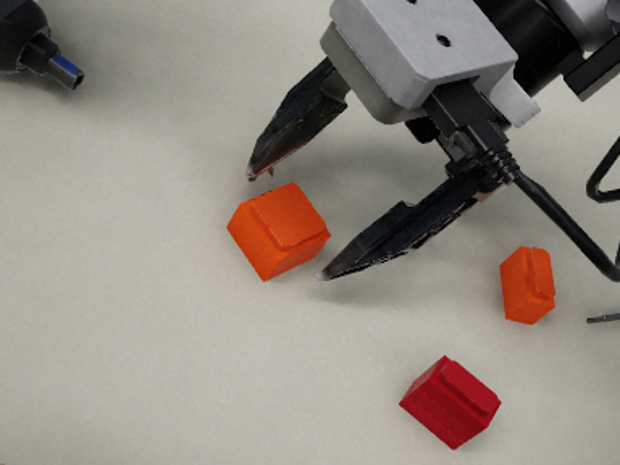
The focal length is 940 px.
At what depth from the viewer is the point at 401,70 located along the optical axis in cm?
30.1

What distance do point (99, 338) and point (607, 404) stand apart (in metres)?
0.246

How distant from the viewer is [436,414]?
15.74 inches

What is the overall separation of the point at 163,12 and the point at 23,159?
0.400ft

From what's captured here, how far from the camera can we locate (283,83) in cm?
48.7

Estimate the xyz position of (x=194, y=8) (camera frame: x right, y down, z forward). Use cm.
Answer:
(-6.0, -11.7, 49.1)

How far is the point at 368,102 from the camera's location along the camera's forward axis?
317 mm

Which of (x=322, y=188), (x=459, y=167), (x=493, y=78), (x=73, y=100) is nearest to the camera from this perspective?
(x=493, y=78)

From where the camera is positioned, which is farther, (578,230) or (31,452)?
(31,452)

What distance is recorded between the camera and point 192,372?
0.383m

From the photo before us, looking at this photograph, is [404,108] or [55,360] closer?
[404,108]

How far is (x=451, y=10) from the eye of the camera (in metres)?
0.327

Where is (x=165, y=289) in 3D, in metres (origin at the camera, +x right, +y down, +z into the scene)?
(-0.061, 0.024, 0.398)

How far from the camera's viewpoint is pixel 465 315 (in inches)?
17.79

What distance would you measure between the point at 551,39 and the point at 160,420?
0.208 m

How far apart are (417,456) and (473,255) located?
0.117m

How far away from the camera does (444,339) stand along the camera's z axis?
0.440 meters
